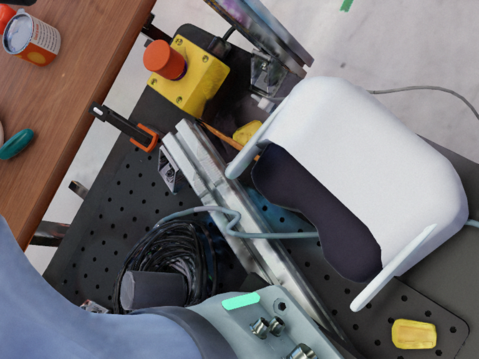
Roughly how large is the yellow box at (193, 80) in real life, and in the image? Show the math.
Physical size ≈ 11.5 cm
Edges: (145, 49), (224, 100)
Size in pixels = √((224 - 145)² + (100 - 49)²) = 94 px
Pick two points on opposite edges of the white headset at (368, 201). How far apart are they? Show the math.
Physical size ≈ 19.2 cm
Edges: (278, 105), (422, 259)
Size in pixels = √((422 - 278)² + (259 - 105)²) = 211 px
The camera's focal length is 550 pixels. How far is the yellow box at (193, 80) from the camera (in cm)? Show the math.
Distance from the camera = focal length · physical size / size in pixels = 550 · 11.5 / 94 = 67.3 cm
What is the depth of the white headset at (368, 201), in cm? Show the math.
Distance from the camera = focal length · physical size / size in pixels = 550 · 19.2 / 211 = 50.0 cm
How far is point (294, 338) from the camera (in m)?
0.515
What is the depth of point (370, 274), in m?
0.486
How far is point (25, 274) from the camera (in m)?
0.291
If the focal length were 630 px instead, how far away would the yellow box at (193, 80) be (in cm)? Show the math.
Distance from the camera = focal length · physical size / size in pixels = 630 · 11.5 / 94 = 77.1 cm
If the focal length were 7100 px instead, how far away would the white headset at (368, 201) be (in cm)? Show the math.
Distance from the camera = focal length · physical size / size in pixels = 7100 · 19.2 / 211 = 646.1 cm
